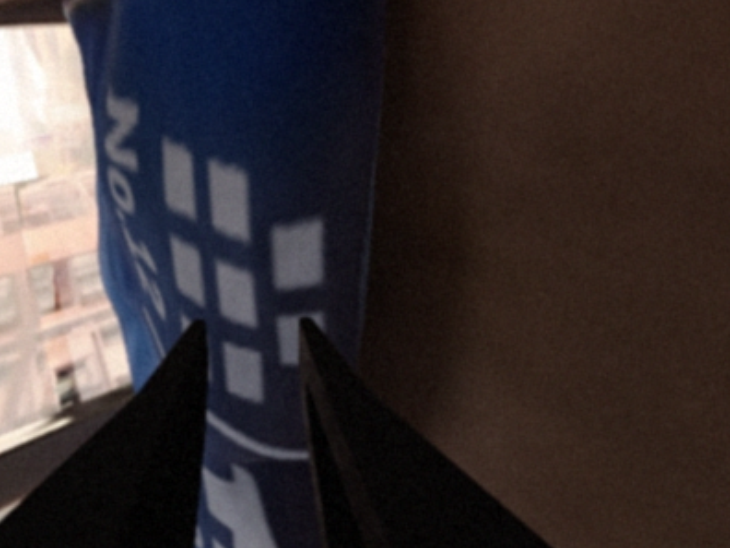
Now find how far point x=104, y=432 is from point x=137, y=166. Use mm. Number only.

85

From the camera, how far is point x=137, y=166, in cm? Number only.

11.4

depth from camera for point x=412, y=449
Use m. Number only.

0.066

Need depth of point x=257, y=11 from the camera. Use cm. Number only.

8.8

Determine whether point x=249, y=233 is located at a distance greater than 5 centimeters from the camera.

Yes

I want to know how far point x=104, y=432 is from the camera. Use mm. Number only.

59

